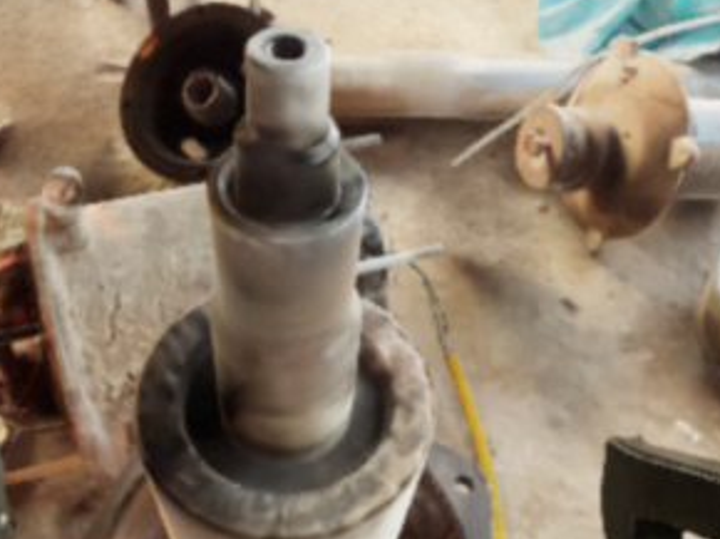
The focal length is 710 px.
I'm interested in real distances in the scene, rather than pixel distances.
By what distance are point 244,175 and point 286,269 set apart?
23 mm

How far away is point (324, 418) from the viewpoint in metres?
0.21

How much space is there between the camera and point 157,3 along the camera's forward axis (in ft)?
3.77

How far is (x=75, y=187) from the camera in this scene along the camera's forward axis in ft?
1.87

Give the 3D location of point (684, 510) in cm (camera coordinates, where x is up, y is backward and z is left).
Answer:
(-2.9, -8.3, -3.8)

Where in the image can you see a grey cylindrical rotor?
(261, 460)

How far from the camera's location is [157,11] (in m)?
1.16

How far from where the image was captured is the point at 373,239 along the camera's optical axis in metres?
0.66

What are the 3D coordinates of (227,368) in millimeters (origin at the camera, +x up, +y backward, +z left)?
(-29, -199, 38)

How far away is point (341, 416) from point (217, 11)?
92.6 centimetres

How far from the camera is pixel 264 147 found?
0.15 metres

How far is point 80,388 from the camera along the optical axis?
1.895 ft

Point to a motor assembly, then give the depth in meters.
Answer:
[681, 142], 0.854 meters

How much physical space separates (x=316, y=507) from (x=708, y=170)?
92.5 cm

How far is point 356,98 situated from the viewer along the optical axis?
112.8 cm
